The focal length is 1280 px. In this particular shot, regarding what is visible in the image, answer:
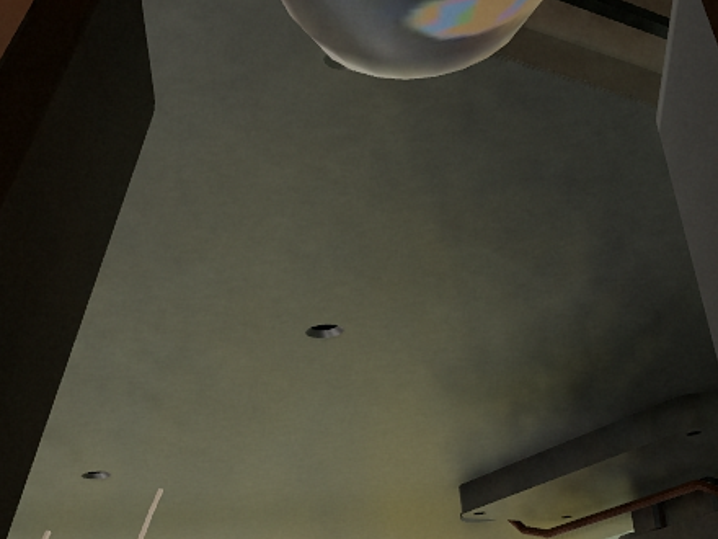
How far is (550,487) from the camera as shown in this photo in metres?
0.605

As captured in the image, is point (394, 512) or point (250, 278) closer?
point (250, 278)

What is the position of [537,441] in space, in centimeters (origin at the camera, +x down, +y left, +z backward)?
(7.9, -8.2, -58.1)

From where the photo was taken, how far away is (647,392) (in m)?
0.523

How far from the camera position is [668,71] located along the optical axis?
0.079 m

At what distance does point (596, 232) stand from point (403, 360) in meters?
0.113

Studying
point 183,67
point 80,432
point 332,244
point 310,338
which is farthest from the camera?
point 80,432

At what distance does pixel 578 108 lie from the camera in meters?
0.297

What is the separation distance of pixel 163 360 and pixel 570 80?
0.199m

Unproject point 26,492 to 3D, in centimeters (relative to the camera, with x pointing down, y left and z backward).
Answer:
(9.9, 14.7, -57.7)

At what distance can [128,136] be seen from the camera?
0.077 metres

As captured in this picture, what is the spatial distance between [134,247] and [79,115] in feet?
0.932

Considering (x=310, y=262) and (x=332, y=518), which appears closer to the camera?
(x=310, y=262)

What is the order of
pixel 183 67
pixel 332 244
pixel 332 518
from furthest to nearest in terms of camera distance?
pixel 332 518 → pixel 332 244 → pixel 183 67

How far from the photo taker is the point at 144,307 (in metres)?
0.387

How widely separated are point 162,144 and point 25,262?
0.795 feet

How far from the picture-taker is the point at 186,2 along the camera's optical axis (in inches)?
9.72

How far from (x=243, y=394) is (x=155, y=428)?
0.165 ft

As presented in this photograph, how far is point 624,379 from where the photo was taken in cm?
50.3

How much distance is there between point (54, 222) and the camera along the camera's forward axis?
0.062 m

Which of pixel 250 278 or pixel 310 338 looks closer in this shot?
pixel 250 278

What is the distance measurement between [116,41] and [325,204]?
10.18 inches

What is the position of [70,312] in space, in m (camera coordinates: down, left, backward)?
(0.002, 0.014, -0.065)
